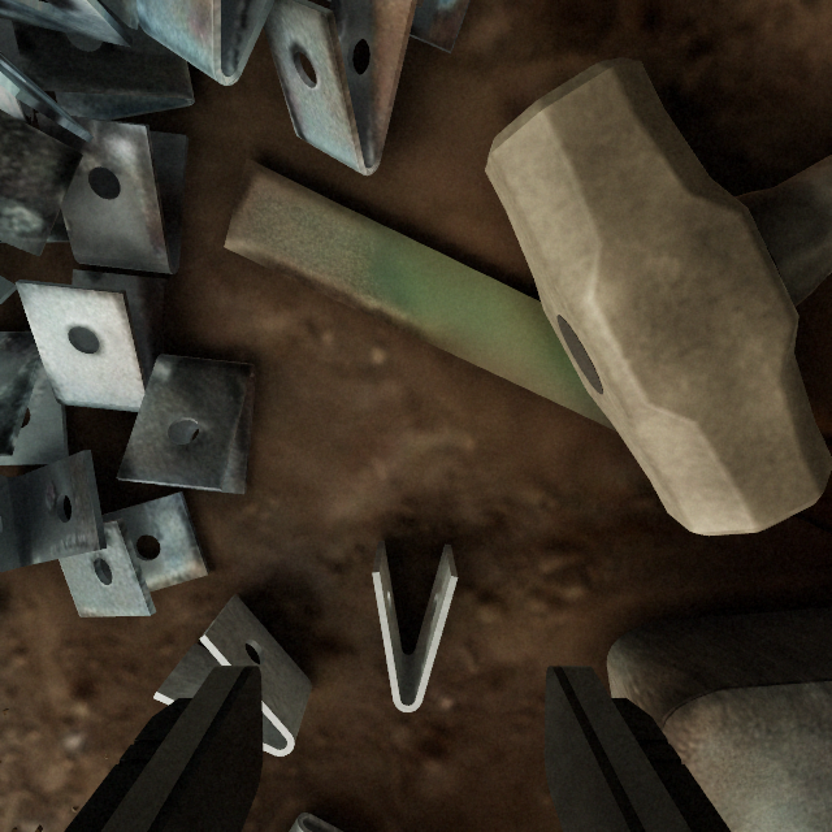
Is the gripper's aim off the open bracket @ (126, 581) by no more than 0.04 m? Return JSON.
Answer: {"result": false}
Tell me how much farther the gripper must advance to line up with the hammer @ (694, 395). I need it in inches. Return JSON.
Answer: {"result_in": 1.7}
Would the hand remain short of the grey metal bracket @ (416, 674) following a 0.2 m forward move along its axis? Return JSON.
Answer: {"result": false}
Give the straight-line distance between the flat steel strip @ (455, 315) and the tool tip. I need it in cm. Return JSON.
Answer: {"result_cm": 11.8}
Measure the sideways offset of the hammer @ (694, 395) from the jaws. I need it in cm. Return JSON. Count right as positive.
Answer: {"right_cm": 6.8}
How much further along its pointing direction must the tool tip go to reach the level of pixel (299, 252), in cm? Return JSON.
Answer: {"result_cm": 8.9}
